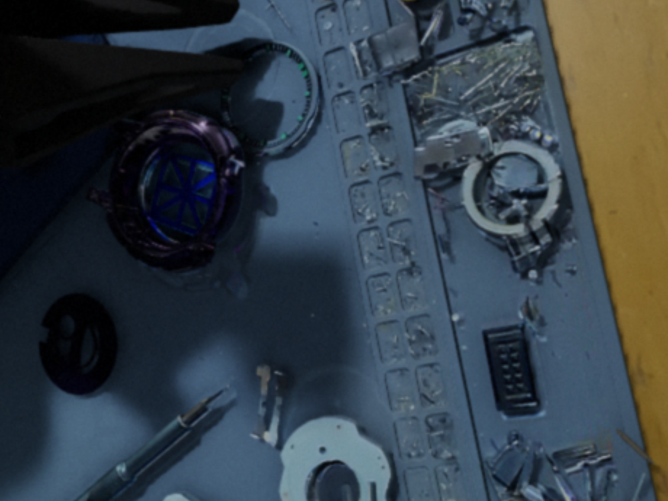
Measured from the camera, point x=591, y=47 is 9 inches away.
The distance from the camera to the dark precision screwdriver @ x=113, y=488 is 11 inches.
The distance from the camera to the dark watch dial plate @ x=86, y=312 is 12 inches.
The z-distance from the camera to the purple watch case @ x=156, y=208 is 11 inches.
